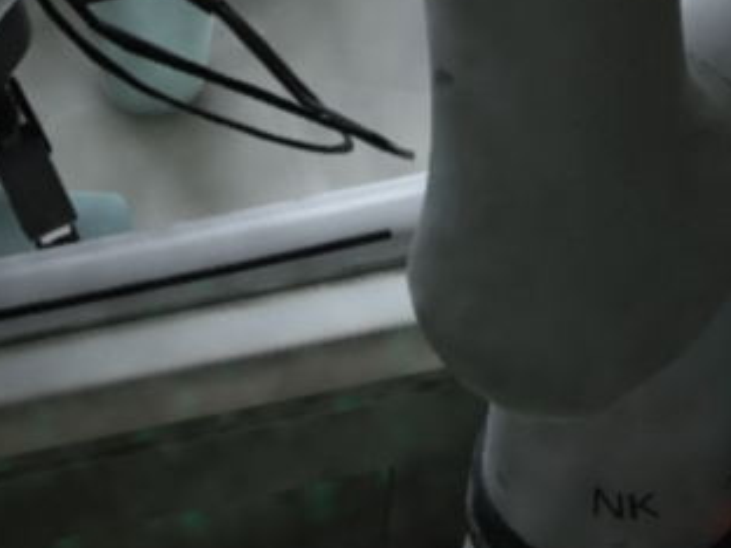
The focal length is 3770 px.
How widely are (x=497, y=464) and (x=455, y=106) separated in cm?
22.7

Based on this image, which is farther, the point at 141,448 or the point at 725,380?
the point at 141,448

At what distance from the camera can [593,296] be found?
1.330 meters

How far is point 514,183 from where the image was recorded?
1337 mm

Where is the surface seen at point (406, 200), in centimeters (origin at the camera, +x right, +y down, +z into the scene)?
(1.9, -3.5, 179.5)

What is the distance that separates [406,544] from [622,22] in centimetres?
63.8

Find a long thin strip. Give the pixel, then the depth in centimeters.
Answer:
[195,275], 164.9 centimeters

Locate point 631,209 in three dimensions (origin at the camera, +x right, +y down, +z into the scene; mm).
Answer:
(94, -23, 1337)

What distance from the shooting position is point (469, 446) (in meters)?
1.874

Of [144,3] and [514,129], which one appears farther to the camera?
[144,3]

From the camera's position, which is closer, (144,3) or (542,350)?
(542,350)

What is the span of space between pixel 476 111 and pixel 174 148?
742 mm

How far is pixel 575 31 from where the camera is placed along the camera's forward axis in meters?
1.329

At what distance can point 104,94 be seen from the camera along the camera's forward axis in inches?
82.78

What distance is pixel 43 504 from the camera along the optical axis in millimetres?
1803

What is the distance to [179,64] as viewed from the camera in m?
1.567

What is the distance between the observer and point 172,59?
1.568 m

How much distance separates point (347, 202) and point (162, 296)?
10.2cm
